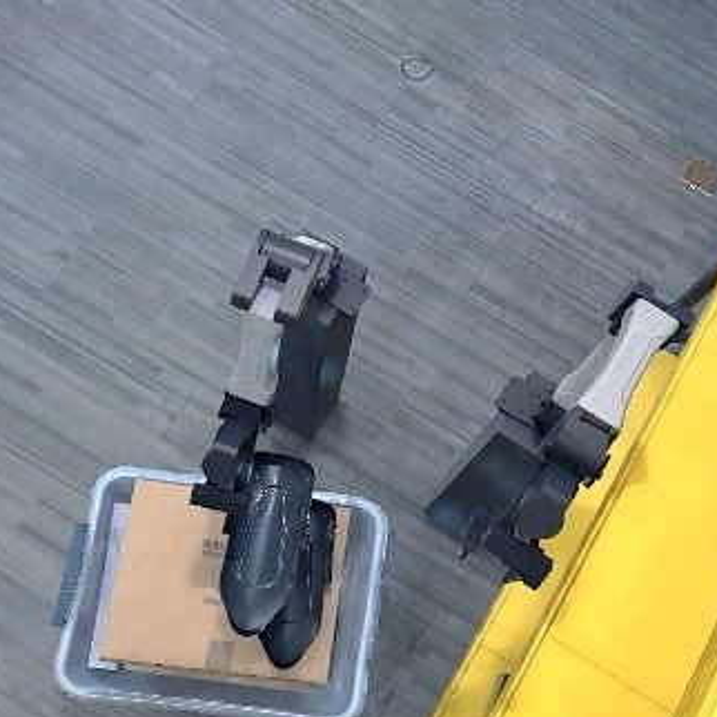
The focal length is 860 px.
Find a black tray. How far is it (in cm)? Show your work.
Position in the image: (272, 555)
Edge pixels: (249, 636), (276, 452)
Size in pixels = √((276 - 249)² + (636 - 452)²) = 186 px
True size ≈ 32.7 cm
Distance = focal length × true size / size in pixels = 860 × 32.7 / 186 = 151.2 cm
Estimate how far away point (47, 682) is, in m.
2.087
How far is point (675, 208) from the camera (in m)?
2.732
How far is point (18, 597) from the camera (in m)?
2.128
